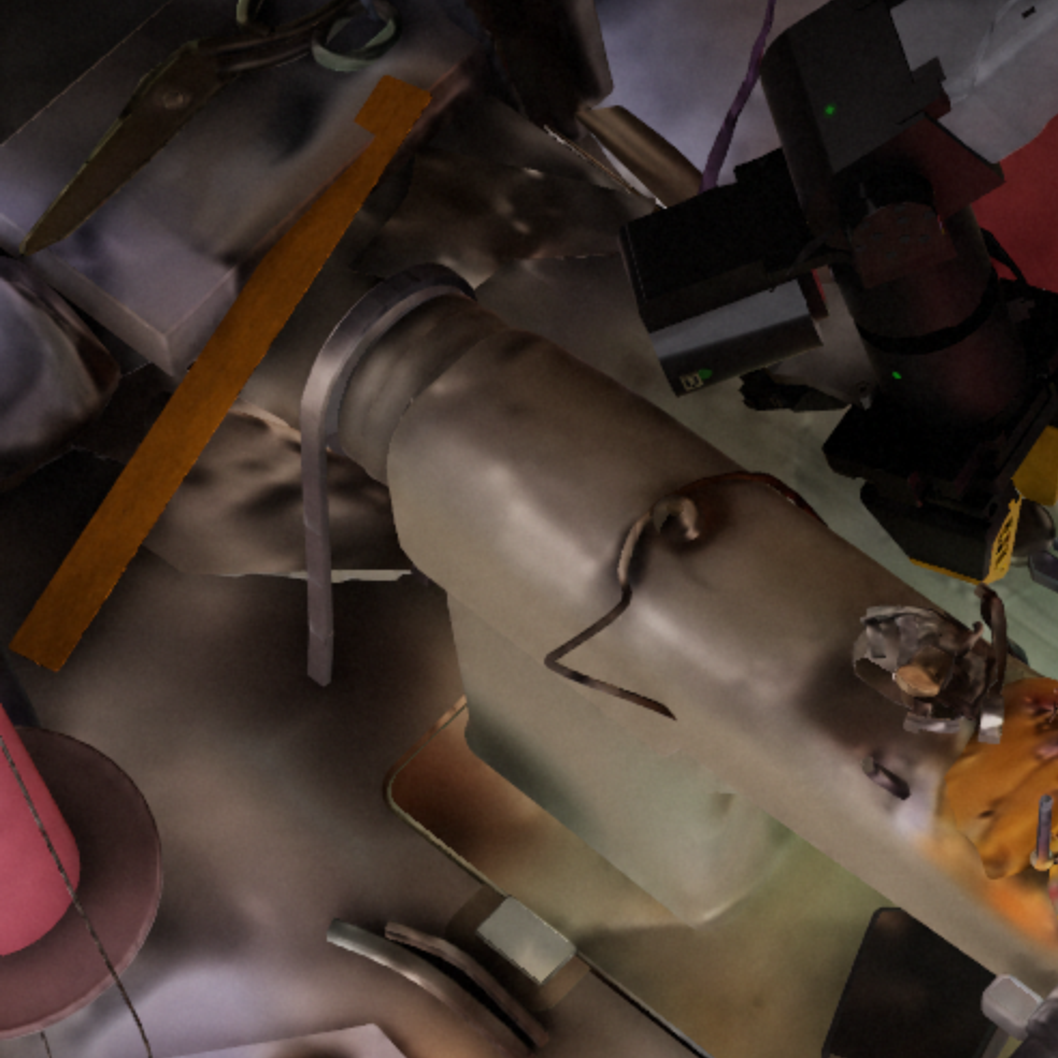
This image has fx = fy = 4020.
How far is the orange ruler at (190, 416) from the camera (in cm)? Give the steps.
Actual size: about 30.6 cm
Endpoints: (32, 660), (407, 84)
Size in the image = sqrt((407 - 32)^2 + (660 - 84)^2) = 687 px
Depth = focal length * actual size / size in the image = 4020 * 30.6 / 687 = 179.1 cm
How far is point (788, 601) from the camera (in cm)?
143.2
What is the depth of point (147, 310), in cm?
171.9
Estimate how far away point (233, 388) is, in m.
1.715
